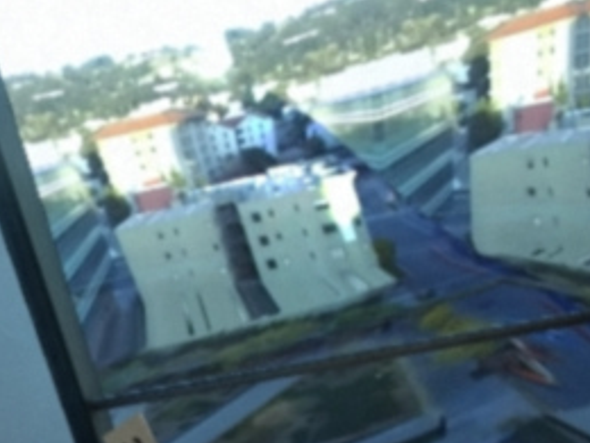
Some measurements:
nearest to cam (pixel [80, 332]|pixel [5, 387]):
Pixel [5, 387].
distance camera to pixel [23, 314]:
113.1 centimeters.
pixel [26, 366] range from camera:
108.6 centimeters.
